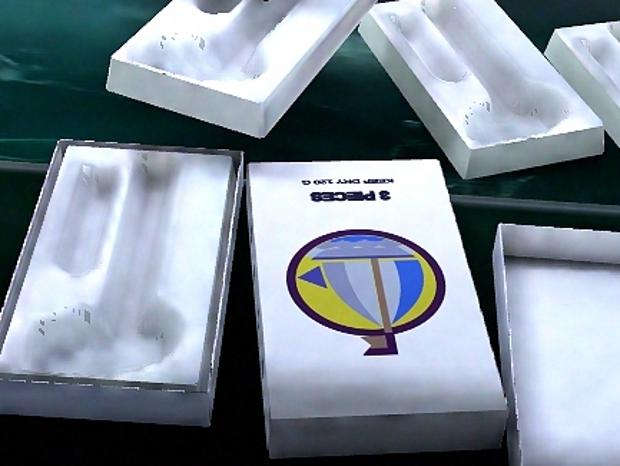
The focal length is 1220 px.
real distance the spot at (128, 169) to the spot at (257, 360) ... 0.14 m
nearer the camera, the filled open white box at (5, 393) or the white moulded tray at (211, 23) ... the filled open white box
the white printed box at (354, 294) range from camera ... 0.61 m
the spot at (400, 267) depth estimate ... 0.63 m
